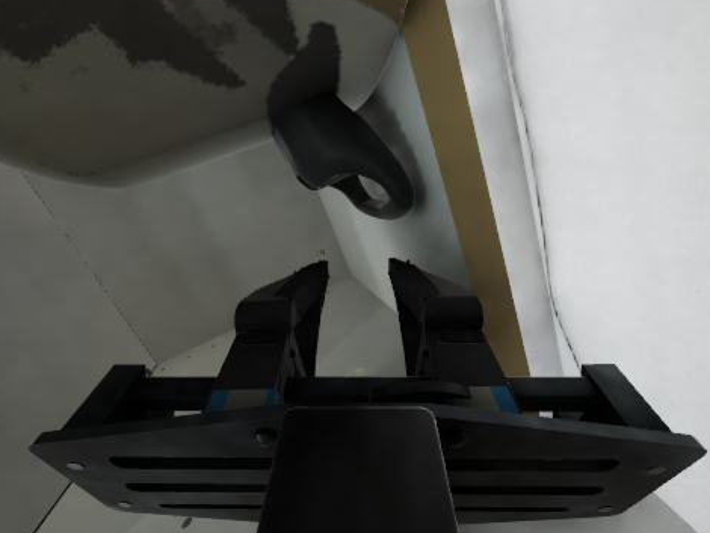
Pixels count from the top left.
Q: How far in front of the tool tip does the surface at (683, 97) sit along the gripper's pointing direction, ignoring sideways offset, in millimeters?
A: 201 mm
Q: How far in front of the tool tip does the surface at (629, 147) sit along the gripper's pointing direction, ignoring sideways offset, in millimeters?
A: 235 mm
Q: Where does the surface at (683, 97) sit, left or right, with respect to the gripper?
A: right
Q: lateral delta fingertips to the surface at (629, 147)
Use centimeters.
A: right 32 cm
